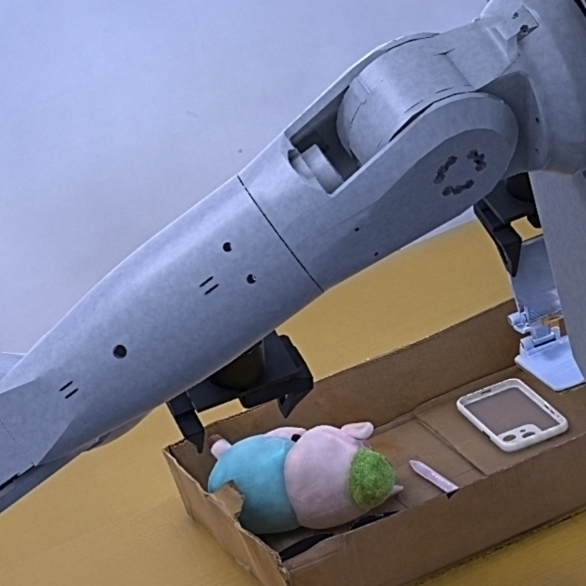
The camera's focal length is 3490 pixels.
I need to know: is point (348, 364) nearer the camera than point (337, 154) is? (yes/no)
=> no
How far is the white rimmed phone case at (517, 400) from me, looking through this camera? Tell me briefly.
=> It's roughly 3.72 meters from the lens.
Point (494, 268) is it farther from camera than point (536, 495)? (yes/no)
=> yes
